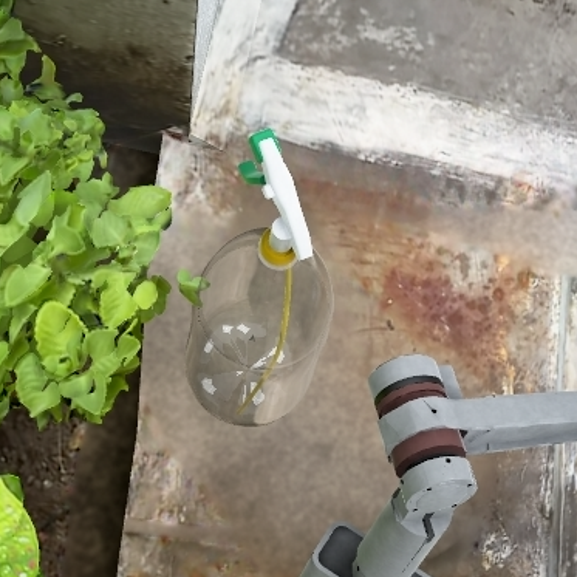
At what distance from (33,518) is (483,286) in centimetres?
49.8

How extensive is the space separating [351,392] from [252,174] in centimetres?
40.3

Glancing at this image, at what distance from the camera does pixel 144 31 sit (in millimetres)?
1351

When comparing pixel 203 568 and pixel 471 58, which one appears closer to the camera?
pixel 203 568

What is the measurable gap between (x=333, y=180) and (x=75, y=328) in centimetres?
41.8

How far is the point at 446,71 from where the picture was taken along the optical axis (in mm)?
1612

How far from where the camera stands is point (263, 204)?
1.543 m

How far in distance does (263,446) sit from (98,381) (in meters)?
0.275

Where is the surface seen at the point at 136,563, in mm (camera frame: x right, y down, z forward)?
(-139, 253, 1417)

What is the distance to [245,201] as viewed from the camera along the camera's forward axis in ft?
5.060

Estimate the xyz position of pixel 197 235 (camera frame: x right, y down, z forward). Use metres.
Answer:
(-0.090, -0.052, 1.526)

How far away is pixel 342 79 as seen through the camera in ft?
5.239

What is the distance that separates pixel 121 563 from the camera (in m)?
1.416

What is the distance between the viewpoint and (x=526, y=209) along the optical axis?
5.149 feet

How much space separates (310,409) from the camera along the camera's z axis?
1480 millimetres

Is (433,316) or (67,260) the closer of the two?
(67,260)

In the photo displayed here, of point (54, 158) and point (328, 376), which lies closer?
point (54, 158)
